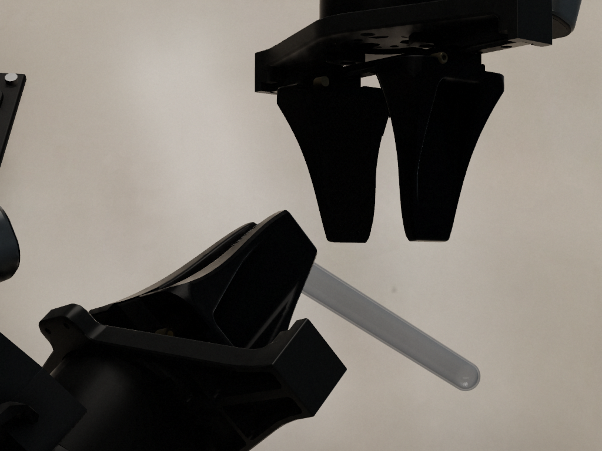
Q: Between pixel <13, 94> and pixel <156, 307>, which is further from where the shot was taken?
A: pixel <13, 94>
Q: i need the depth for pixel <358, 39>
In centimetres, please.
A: approx. 49.3 cm
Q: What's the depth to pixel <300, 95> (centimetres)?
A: approx. 50.0 cm
